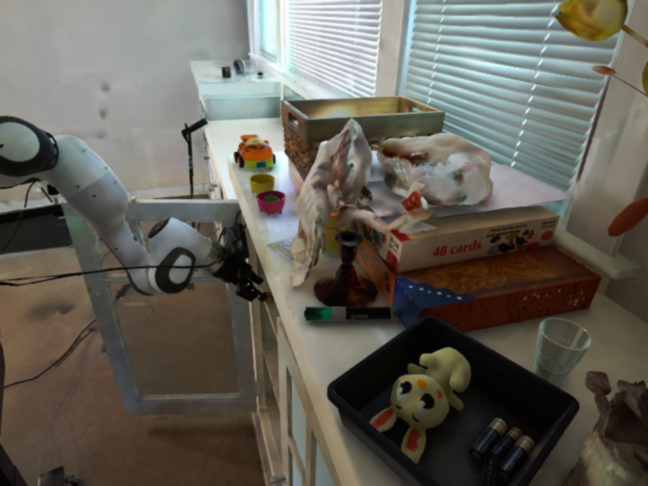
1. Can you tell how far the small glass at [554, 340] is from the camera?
Estimated at 477 millimeters.
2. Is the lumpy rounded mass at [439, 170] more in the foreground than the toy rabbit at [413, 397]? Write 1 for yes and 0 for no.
0
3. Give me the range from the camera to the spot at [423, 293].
The spot at [423, 293] sits about 520 millimeters away.
